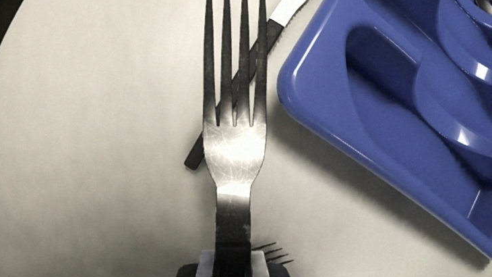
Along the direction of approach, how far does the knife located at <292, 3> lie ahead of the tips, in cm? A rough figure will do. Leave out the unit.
8

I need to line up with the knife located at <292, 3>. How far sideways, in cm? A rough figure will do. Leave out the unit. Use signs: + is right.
4

